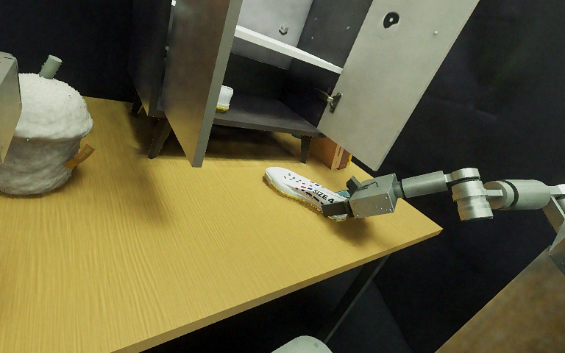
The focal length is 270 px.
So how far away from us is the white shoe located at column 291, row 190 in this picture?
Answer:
Somewhere near 68.3cm.
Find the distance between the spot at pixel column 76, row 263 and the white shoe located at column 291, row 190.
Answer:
Around 45.0cm, point to point.
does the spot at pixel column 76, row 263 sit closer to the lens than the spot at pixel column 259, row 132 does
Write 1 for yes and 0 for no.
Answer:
1
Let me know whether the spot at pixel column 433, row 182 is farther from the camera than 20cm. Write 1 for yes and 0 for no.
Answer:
1
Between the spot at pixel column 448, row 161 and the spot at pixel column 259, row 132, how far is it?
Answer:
It comes to 86.5cm.
